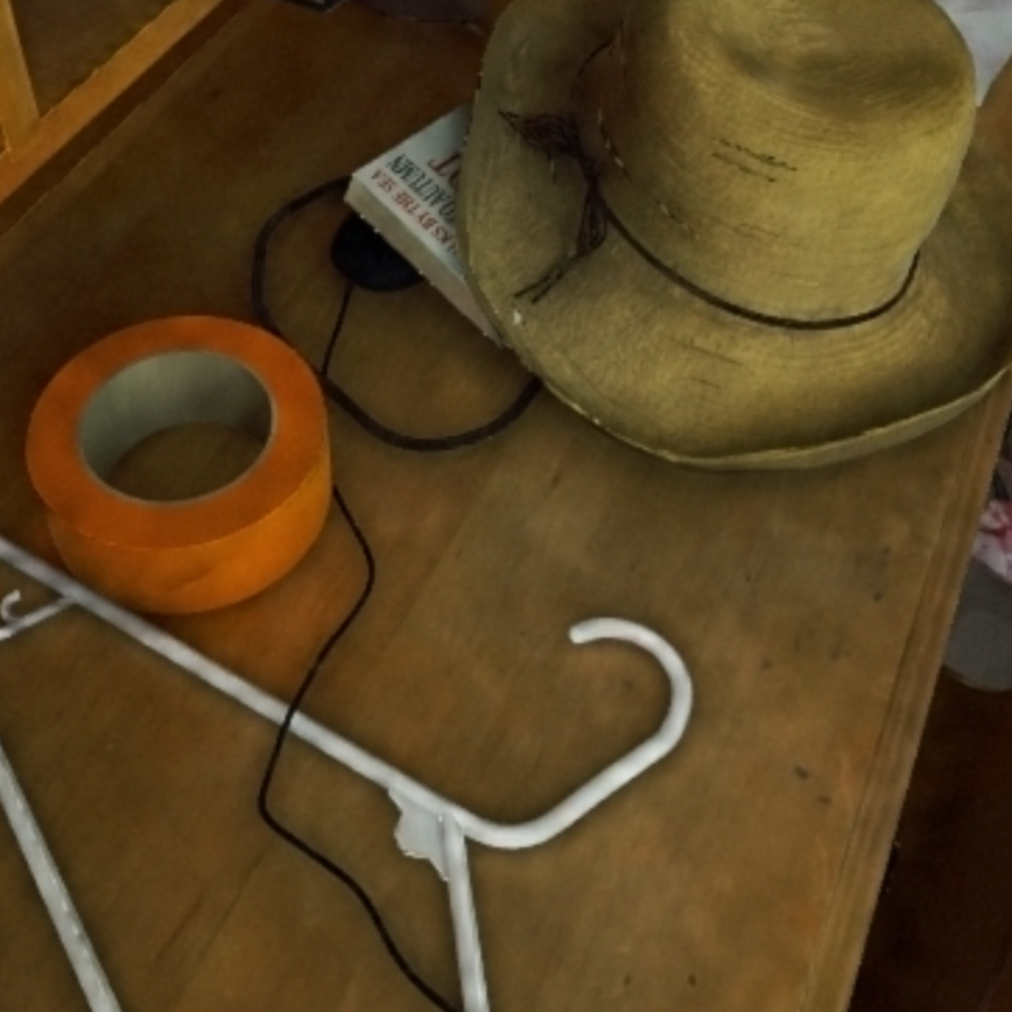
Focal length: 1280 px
How broad is the orange tape roll @ 138,384, in mm? Tell me briefly.
Around 115 mm across.

Compute the depth of the straw hat @ 775,132 in camera coordinates. Use mm. Tell me briefly.
Close to 501 mm.

Please tell me the depth of the orange tape roll @ 138,384 as seen from the camera. Use mm. Answer in a sentence.
It's 545 mm away.

